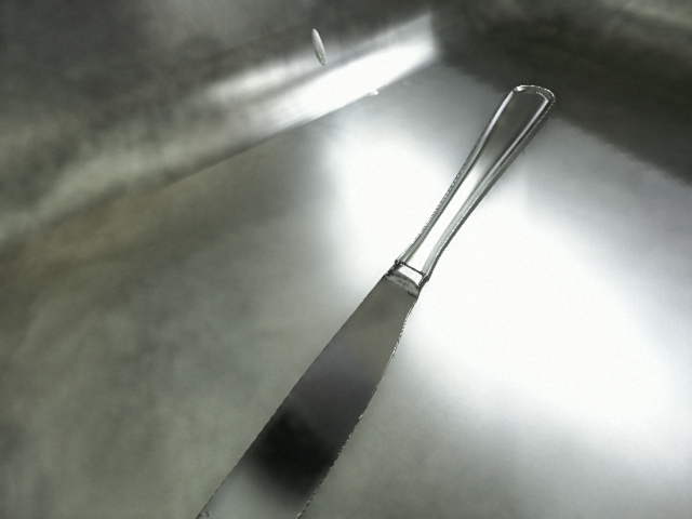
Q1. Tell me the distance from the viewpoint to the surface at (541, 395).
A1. The camera sees the surface at (541, 395) at a depth of 72 mm.

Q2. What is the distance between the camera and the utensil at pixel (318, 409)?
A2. The camera sees the utensil at pixel (318, 409) at a depth of 75 mm.

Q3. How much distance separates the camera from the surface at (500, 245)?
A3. The depth of the surface at (500, 245) is 95 mm.

